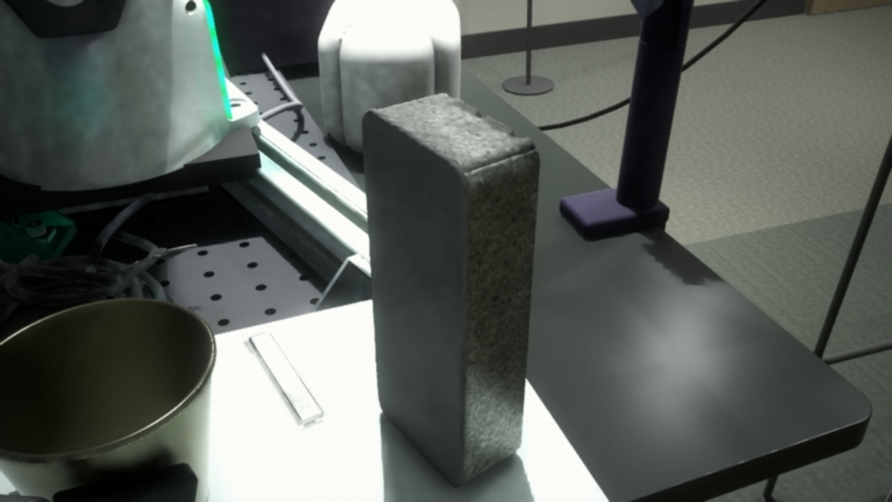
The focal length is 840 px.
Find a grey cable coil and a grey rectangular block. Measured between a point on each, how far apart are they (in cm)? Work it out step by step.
Grey cable coil: at (118, 279), depth ≈ 44.6 cm
Grey rectangular block: at (435, 190), depth ≈ 23.4 cm
Difference in the image plane ≈ 17.4 cm
Depth difference = 44.6 − 23.4 = 21.2 cm
Total distance = √(difference in the image plane² + depth difference²) = √(17.4² + 21.2²) = 27.4 cm
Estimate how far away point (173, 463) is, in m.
0.242
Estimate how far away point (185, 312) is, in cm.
26.8
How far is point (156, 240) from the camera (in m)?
0.526
